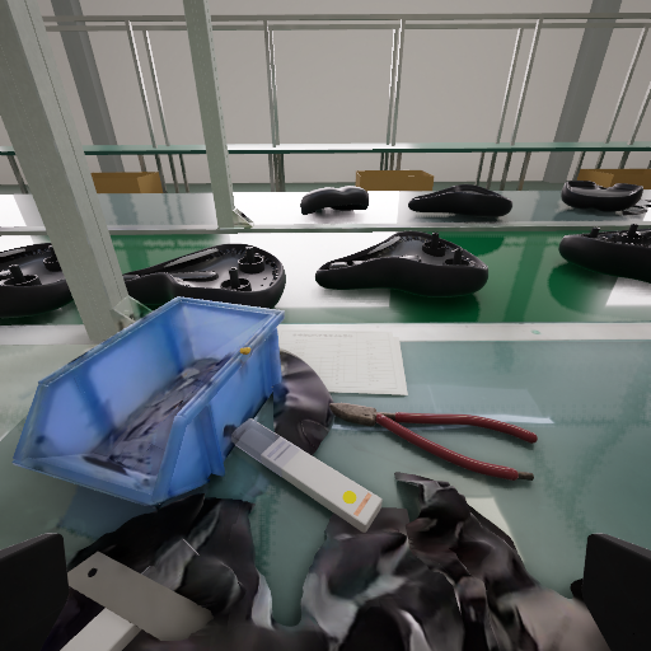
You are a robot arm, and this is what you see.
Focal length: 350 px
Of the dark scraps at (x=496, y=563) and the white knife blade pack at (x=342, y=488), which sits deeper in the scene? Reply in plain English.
The white knife blade pack lies farther out.
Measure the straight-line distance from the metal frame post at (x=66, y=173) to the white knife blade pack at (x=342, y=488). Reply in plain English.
I'd say 369 mm.
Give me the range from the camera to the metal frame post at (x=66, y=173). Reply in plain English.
It's 328 mm away.
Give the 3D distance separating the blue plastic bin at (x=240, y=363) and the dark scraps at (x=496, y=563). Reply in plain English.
Just about 197 mm.
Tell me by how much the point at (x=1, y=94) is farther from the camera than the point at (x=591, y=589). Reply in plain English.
Something like 231 mm.
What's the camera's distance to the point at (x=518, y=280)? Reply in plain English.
The point at (x=518, y=280) sits about 602 mm away.
